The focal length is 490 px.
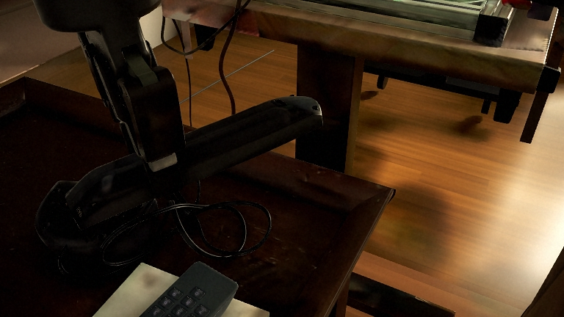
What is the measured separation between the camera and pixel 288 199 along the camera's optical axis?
49.8cm

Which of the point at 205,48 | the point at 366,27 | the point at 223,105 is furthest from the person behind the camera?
the point at 223,105

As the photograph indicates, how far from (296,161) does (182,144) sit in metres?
0.212

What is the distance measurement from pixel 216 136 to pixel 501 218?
1292mm

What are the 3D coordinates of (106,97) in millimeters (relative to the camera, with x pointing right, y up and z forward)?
(-123, 43, 345)

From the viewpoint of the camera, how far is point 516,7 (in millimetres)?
681

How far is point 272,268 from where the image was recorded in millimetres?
424

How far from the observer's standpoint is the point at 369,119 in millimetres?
1879

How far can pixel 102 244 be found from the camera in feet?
1.260

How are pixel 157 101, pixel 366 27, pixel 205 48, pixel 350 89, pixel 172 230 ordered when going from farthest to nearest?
pixel 205 48 → pixel 350 89 → pixel 366 27 → pixel 172 230 → pixel 157 101

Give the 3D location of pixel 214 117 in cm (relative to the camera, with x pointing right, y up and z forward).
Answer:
(-25.9, 15.6, 188.0)

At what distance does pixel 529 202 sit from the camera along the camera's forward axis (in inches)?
59.14

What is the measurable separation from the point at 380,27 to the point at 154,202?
1.491 ft

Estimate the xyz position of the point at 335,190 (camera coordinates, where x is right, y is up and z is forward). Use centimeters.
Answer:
(5.2, -3.1, 47.9)

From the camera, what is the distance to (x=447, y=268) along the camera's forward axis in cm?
129.0

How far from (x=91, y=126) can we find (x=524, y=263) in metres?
1.171

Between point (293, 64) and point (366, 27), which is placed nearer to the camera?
point (366, 27)

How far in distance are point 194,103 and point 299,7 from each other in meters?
1.239

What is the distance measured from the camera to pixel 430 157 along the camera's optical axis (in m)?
1.688

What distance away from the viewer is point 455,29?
685 mm

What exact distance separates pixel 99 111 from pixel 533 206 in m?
1.343

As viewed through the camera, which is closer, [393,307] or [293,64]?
[393,307]

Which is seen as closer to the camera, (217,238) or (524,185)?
(217,238)
